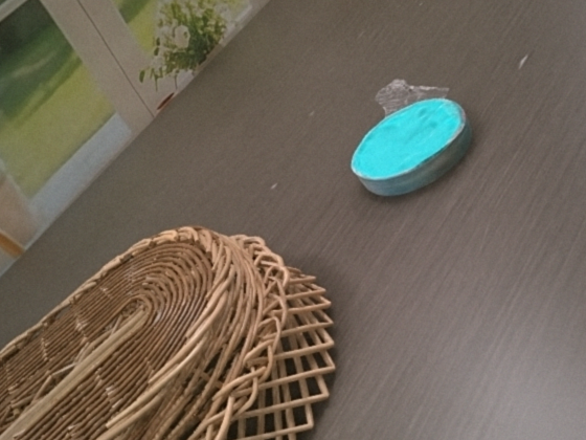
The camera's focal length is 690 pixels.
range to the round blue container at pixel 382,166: 49 cm
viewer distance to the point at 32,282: 74 cm
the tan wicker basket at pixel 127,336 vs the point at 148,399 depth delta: 6 cm
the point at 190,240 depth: 43 cm
